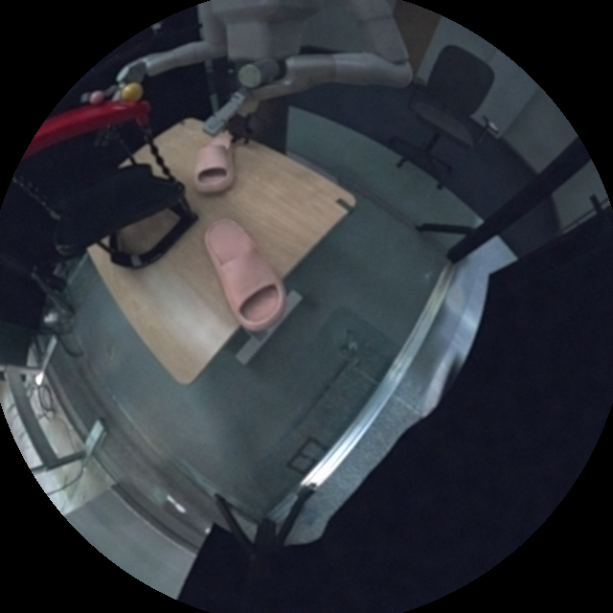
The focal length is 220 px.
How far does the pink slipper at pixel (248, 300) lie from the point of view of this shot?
40.7cm.

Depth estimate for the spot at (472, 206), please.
144.0cm.

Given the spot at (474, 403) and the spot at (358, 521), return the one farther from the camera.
The spot at (474, 403).

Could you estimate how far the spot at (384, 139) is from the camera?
153.4cm.

